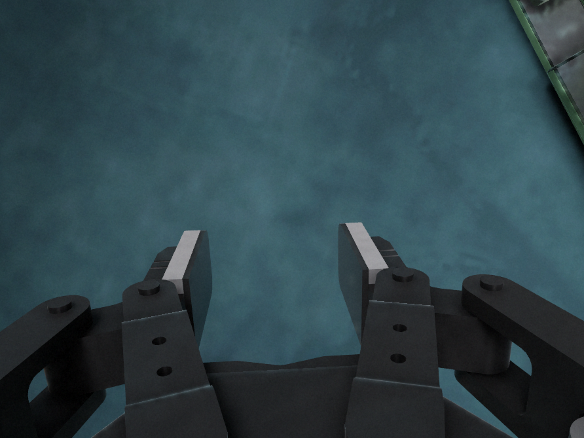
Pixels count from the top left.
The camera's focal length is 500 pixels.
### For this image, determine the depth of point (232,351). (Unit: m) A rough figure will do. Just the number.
0.27

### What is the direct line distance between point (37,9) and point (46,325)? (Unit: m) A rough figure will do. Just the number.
0.22

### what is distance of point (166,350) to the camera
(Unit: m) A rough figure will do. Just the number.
0.08

